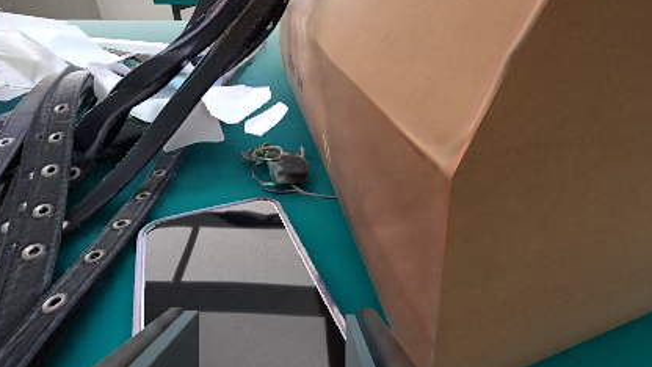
Input: What's the distance to the straight black eyelet strap near (5,363) from the camera position, in meters? Round it. Answer in JSON.
Output: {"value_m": 0.10}
Input: What's the distance to point (237,341) from the camera position, in meters? Round it. Answer in JSON.
Output: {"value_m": 0.12}
Input: What's the distance to point (206,232) from the camera position, in meters? Round it. Answer in JSON.
Output: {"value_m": 0.17}
